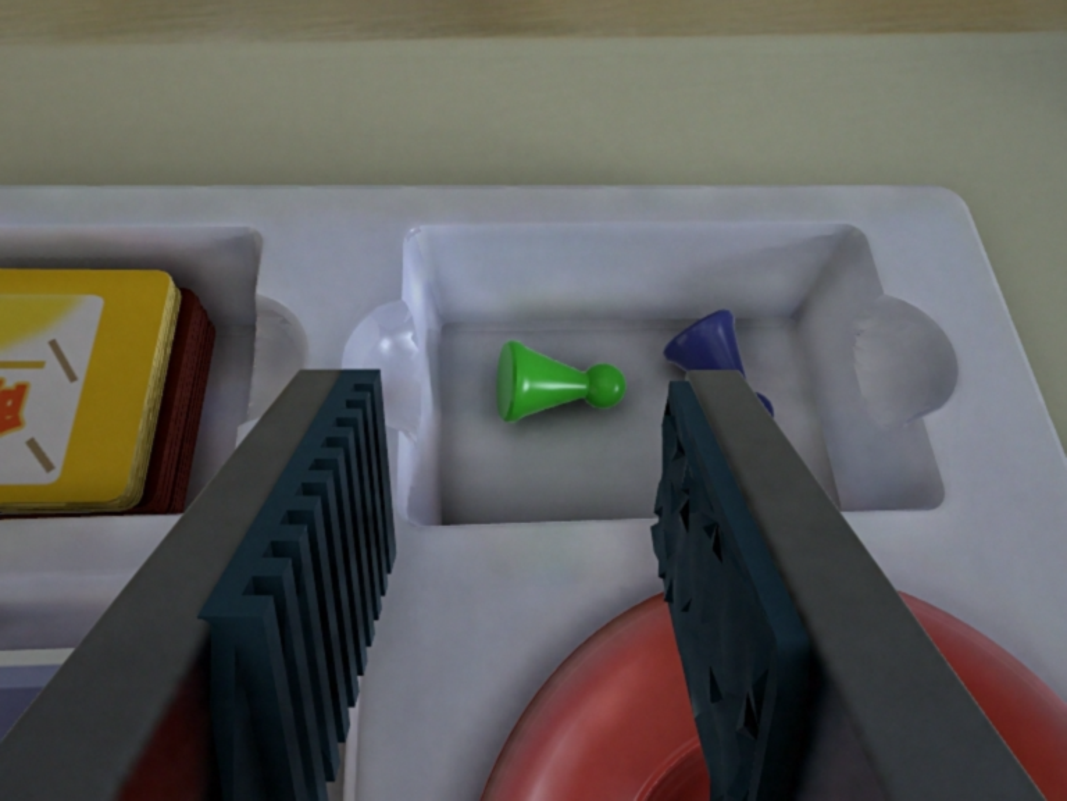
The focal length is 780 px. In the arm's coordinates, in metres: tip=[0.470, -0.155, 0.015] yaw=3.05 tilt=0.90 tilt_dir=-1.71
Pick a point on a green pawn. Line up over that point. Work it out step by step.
Green pawn: at (528, 380)
Where the gripper would land: (508, 561)
Offset right in the image ≈ 0.003 m
Offset up in the image ≈ 0.039 m
Image right, in the arm's axes = (cos(yaw), sin(yaw)) = (cos(3.05), sin(3.05)) = (-0.996, 0.091)
Image up, in the arm's axes = (-sin(yaw), cos(yaw)) = (-0.091, -0.996)
Move = offset right * image right + offset up * image up = 0.003 * (-0.996, 0.091) + 0.039 * (-0.091, -0.996) = (-0.007, -0.039) m
Goal = tip + move = (0.470, -0.155) + (-0.007, -0.039) = (0.463, -0.194) m
Distance to move = sqrt((-0.007)^2 + (-0.039)^2) = 0.040 m
Lined up before moving (within 0.02 m)? 0.040 >= 0.02, so no
